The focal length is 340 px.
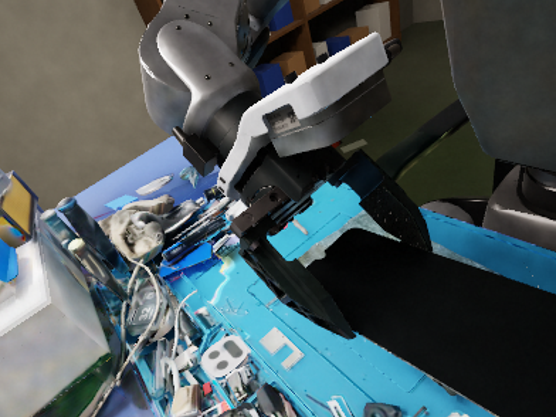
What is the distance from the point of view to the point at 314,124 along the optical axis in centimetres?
13.8

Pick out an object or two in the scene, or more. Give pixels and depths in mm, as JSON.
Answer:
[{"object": "crumpled cloth", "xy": [153, 238], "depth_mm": 391}]

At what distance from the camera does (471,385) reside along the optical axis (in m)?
0.14

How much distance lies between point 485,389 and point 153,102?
0.749 feet

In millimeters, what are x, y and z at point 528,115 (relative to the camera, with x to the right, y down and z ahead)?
(182, -64, 279)

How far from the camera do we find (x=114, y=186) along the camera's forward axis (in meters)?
0.69

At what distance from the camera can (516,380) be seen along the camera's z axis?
142mm

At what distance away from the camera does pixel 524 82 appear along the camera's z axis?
262 mm

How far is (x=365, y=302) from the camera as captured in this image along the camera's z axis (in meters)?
0.19

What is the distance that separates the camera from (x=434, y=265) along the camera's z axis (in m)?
0.20

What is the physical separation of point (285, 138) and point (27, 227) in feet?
0.90

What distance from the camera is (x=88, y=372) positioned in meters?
0.24

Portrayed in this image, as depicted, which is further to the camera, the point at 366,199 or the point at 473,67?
the point at 473,67

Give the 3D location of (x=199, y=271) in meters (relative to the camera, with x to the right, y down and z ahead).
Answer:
(-0.095, 0.077, 0.381)

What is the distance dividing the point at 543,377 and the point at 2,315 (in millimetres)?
304

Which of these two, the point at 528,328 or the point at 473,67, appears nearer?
the point at 528,328

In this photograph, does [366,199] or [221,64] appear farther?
[366,199]

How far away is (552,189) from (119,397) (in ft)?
1.41
